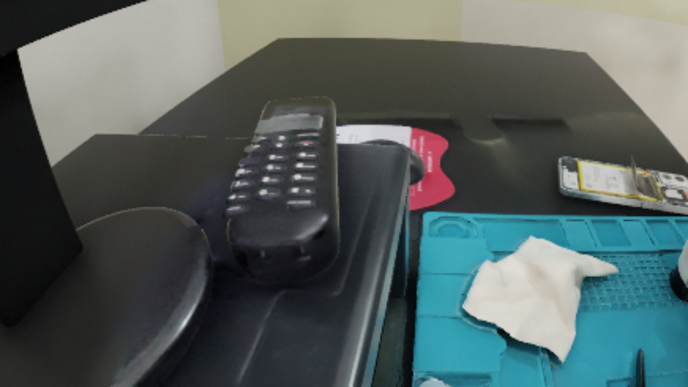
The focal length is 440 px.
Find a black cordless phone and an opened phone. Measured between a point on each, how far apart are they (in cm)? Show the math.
Black cordless phone: at (261, 210), depth ~ 17.7 cm
Opened phone: at (584, 176), depth ~ 44.4 cm
Offset across the image ~ 25.7 cm
Depth offset = 44.4 - 17.7 = 26.7 cm
Distance = sqrt(offset across the image**2 + depth offset**2) = sqrt(25.7**2 + 26.7**2) = 37.1 cm
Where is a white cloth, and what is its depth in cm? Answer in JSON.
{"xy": [515, 289], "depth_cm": 27.6}
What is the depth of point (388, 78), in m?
0.749
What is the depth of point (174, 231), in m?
0.188
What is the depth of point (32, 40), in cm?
11.2
